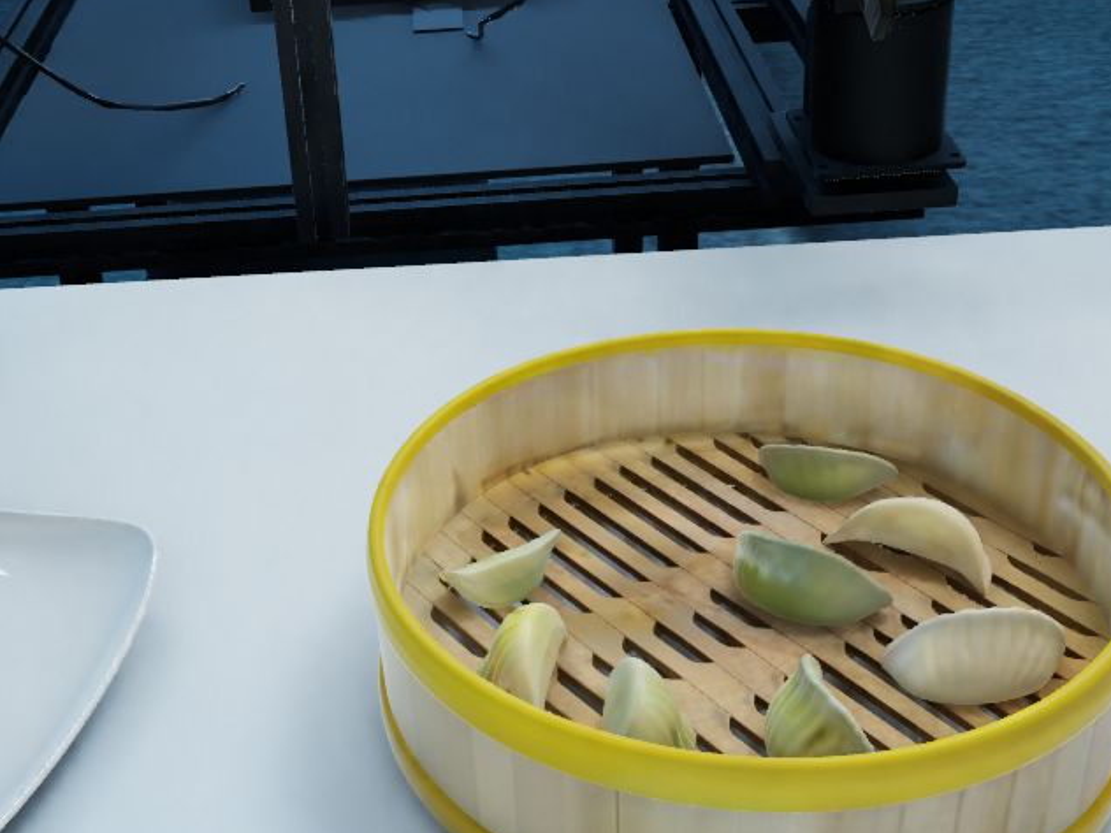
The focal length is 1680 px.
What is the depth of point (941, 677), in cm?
54.3
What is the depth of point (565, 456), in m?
0.689
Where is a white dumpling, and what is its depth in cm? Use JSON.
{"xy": [995, 661], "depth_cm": 53.9}
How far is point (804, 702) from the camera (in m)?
0.515
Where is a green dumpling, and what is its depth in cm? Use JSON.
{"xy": [767, 572], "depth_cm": 58.4}
